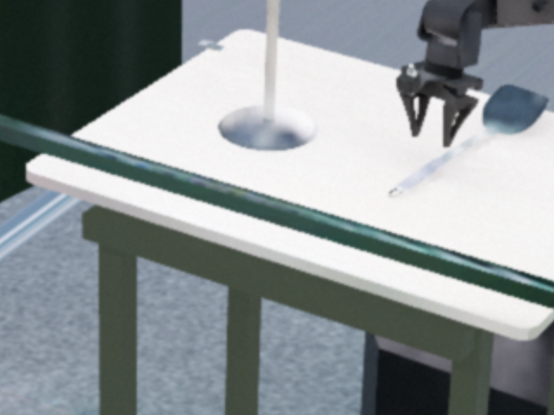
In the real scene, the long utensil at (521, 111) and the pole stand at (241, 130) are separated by 0.43 m, point to point.
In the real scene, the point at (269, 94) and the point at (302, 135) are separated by 0.08 m, point to point.
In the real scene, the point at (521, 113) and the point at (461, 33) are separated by 0.31 m, point to point.
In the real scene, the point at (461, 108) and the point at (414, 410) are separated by 0.77 m, point to point.
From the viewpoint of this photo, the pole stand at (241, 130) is 3.31 m away.
